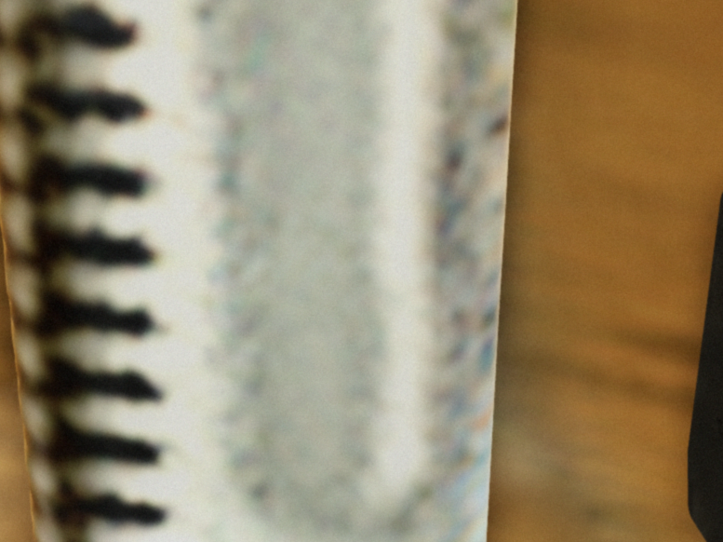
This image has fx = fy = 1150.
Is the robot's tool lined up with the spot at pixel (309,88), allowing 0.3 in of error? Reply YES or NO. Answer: NO
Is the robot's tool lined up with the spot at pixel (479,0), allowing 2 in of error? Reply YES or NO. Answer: YES
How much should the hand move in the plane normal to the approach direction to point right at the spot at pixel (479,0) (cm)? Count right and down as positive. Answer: (1.2, -2.3)
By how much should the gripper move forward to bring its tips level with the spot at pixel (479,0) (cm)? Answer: 0.5
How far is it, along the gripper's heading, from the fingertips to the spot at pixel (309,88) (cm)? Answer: 0.5
